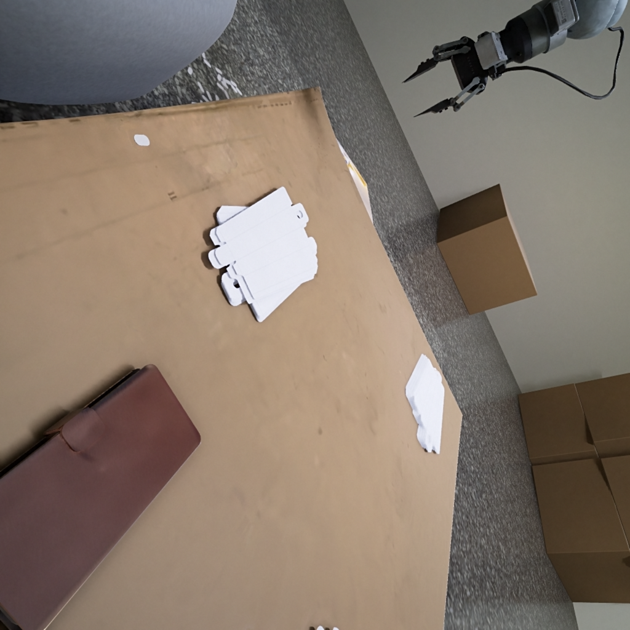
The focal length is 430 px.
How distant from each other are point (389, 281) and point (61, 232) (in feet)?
2.468

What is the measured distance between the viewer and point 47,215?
332 millimetres

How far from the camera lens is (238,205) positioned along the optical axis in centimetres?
56.2

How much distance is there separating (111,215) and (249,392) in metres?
0.224

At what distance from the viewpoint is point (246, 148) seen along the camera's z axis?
615mm

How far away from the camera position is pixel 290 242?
626mm

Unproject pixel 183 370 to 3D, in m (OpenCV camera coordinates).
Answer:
(-0.124, 0.052, 0.405)

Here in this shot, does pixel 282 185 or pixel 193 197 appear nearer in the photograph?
pixel 193 197

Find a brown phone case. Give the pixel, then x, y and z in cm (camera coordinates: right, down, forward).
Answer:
(57,504), at (-15.8, 11.7, 26.5)

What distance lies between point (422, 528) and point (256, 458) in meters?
0.427

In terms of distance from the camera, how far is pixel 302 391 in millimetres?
562

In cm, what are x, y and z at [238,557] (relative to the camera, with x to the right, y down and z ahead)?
(-7.0, 22.1, 39.4)

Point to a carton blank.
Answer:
(263, 226)

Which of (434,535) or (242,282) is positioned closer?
(242,282)

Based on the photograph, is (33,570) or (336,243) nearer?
(33,570)

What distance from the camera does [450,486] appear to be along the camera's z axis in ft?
2.964

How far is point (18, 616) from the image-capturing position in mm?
233

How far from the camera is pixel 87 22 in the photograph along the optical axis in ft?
1.296

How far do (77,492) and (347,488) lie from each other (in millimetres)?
380
